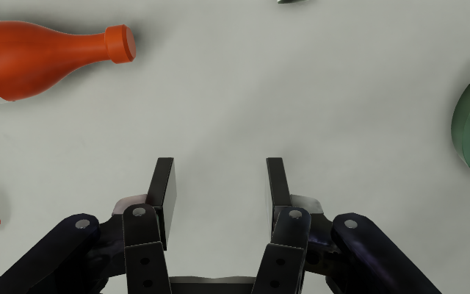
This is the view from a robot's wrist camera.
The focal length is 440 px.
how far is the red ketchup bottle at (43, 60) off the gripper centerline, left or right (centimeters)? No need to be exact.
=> Left: 7 centimeters
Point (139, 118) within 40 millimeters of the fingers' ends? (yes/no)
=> No
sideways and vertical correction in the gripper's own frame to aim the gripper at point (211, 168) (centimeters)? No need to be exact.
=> Left: 1 centimeter / down: 2 centimeters
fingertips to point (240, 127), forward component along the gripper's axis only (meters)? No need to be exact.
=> Around 0.04 meters
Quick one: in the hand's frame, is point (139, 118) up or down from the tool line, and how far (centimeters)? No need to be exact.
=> Up: 1 centimeter
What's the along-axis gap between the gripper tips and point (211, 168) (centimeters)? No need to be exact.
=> Around 4 centimeters
